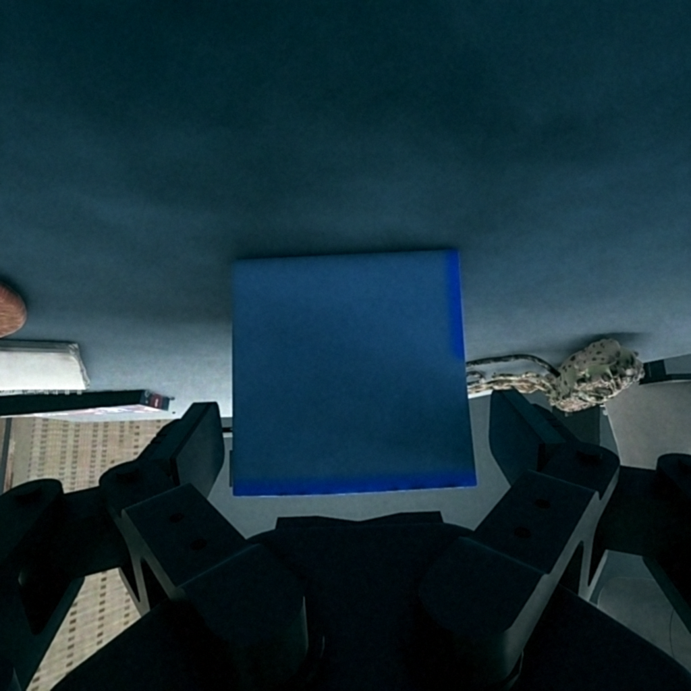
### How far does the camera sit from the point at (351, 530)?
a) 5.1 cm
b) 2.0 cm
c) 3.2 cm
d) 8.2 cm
d

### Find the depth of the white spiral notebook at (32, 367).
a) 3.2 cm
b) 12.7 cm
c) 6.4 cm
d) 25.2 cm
d

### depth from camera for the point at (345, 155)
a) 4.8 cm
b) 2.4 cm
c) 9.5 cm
c

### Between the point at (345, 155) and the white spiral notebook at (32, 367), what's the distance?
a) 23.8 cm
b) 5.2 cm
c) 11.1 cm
a

